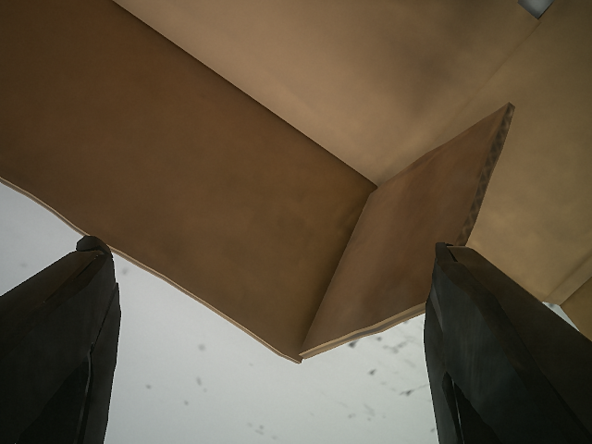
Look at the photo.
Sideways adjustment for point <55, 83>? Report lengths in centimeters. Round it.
Approximately 4 cm left.
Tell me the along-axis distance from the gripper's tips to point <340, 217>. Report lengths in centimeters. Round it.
Around 5 cm to go.
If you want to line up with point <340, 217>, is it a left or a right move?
Right for point <340, 217>.
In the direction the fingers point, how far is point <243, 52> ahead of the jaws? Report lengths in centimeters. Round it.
7 cm along the approach axis.
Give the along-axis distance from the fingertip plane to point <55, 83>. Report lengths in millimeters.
53 mm forward.
